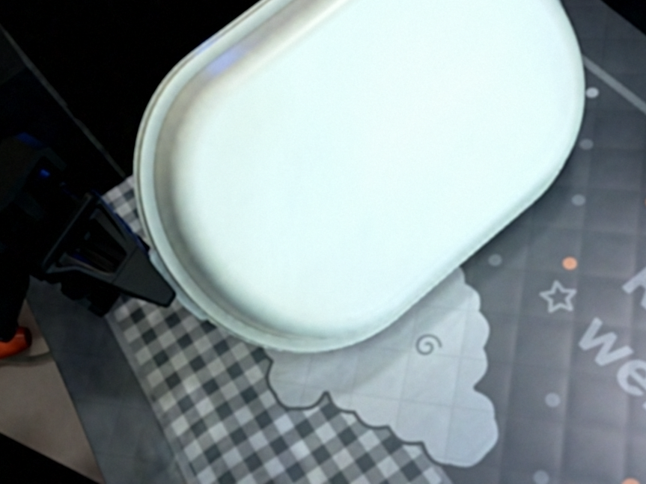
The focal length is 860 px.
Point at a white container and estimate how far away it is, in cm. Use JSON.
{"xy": [265, 216], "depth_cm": 49.2}
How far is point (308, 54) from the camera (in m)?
0.491
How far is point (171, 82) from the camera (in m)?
0.512
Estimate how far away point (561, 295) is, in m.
0.551
